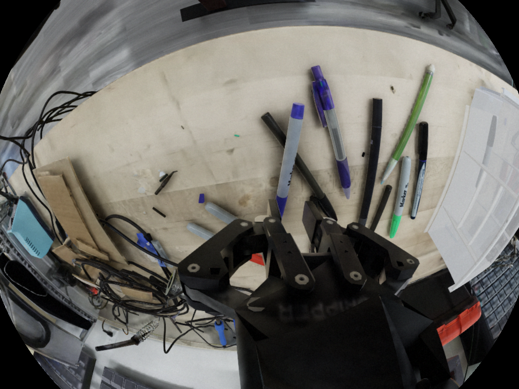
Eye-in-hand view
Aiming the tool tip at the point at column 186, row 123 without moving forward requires four inches left and three inches up.
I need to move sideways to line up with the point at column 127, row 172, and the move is seven inches left.
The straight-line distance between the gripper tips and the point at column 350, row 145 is three inches.
